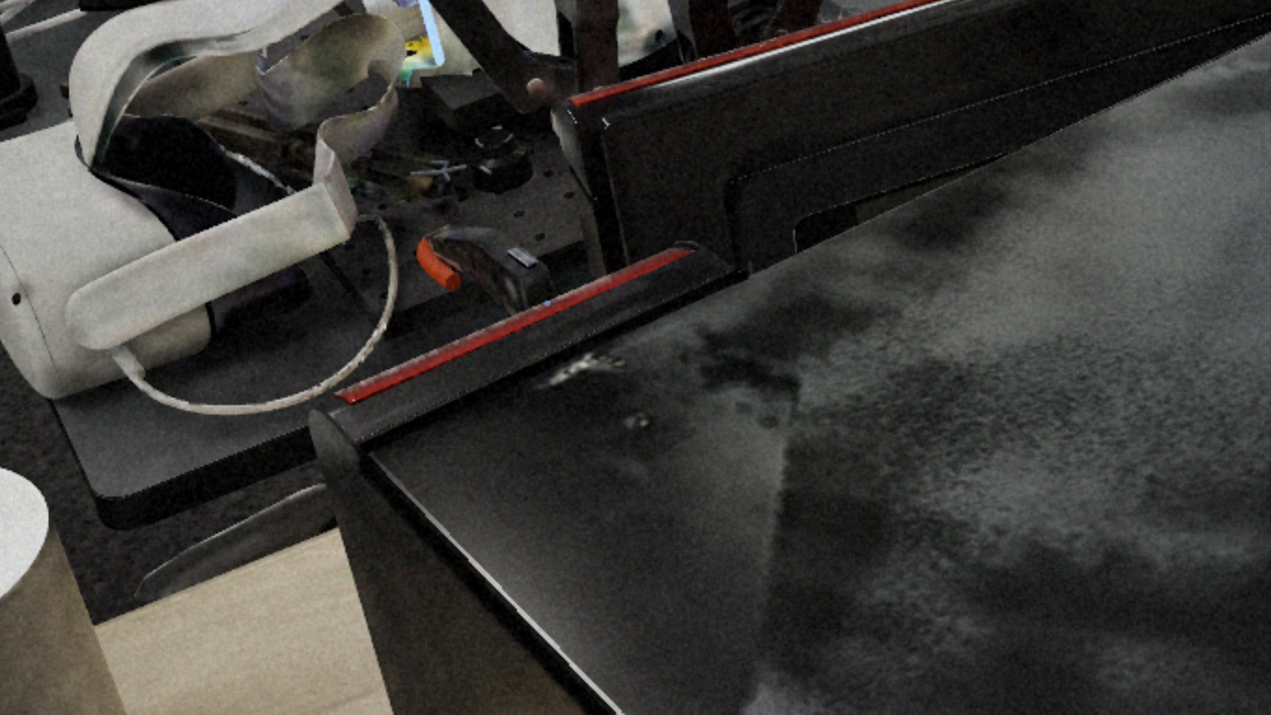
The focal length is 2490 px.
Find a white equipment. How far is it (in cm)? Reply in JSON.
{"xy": [99, 249], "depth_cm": 106.9}
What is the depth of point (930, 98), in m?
0.673
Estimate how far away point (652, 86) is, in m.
0.659
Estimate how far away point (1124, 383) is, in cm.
52.4
